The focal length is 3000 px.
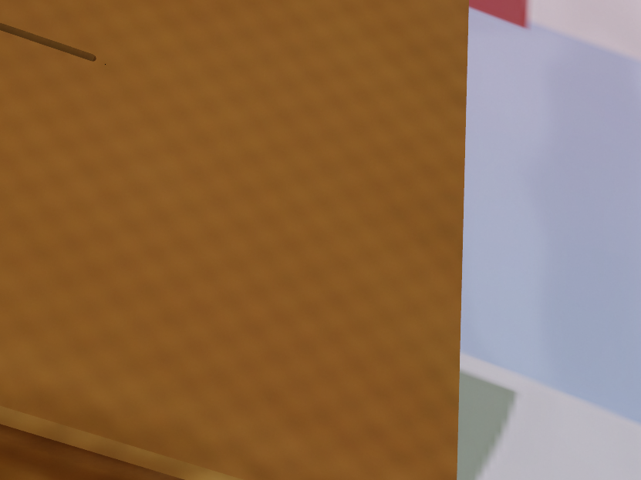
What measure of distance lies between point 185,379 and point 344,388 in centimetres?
2.8

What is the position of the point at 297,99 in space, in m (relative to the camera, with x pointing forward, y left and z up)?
(0.514, 0.004, 0.024)

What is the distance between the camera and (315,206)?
500 millimetres

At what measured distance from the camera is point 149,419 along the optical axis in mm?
458

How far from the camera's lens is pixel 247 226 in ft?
1.611

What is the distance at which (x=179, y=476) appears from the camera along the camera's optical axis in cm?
45.8

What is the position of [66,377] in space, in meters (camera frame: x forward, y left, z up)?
(0.456, 0.039, -0.021)

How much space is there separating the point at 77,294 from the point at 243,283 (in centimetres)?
3.0

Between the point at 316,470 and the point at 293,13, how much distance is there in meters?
0.098

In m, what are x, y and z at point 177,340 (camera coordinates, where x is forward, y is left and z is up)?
(0.470, 0.022, -0.016)

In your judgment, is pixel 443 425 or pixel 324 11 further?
pixel 324 11

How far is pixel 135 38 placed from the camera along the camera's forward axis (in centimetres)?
50.7

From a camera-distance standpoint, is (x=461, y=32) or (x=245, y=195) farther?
(x=461, y=32)

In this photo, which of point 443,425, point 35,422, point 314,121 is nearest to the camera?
point 35,422

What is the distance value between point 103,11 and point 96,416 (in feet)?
0.280

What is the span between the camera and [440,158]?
0.520 m

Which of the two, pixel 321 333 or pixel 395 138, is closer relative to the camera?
pixel 321 333

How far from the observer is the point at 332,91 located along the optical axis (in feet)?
1.704

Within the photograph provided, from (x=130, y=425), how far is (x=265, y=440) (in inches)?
0.89

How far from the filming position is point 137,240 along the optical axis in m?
0.479

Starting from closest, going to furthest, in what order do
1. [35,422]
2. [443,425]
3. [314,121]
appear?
[35,422] → [443,425] → [314,121]

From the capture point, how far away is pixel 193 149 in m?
0.497
